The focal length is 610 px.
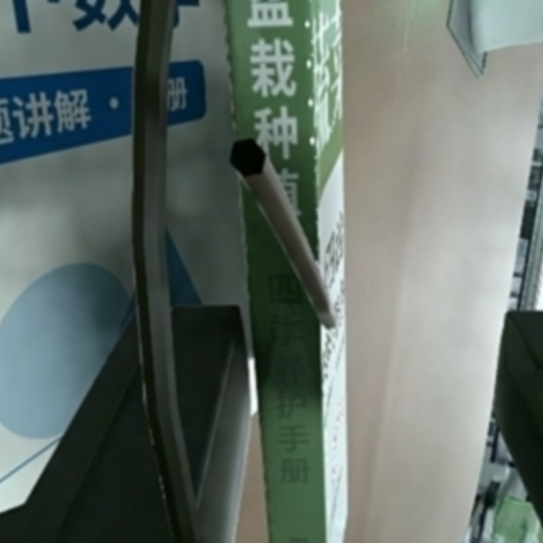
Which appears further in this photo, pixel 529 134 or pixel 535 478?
pixel 529 134

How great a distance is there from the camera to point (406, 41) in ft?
1.563

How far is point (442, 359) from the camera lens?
0.812 metres

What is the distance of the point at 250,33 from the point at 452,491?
112.7cm

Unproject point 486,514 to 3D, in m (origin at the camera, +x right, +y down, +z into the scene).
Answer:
(0.643, 0.724, 1.796)

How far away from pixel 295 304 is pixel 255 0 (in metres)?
0.038

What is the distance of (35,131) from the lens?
6.27 inches

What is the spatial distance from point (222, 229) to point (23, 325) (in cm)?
9.2

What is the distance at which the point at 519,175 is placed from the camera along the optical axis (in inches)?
44.70

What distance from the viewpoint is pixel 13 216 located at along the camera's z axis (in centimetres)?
15.9

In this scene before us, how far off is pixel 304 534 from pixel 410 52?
18.09 inches

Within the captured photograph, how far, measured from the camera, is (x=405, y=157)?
1.721 feet

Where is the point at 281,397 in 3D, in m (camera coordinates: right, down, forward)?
(0.002, 0.018, 0.089)

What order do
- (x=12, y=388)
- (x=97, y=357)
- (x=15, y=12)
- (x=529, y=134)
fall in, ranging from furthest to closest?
1. (x=529, y=134)
2. (x=97, y=357)
3. (x=12, y=388)
4. (x=15, y=12)

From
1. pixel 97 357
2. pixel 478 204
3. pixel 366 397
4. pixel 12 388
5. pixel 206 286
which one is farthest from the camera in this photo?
pixel 478 204

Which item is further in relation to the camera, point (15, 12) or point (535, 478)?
point (15, 12)

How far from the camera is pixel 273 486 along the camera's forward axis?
0.097 metres

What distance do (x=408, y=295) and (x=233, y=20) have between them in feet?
1.861

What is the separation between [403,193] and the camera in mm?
538

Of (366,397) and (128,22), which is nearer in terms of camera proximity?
(128,22)

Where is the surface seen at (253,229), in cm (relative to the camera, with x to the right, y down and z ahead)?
(-0.2, -0.5, 7.6)

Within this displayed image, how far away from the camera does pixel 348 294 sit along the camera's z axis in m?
0.464

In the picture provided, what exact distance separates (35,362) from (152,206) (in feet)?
0.554
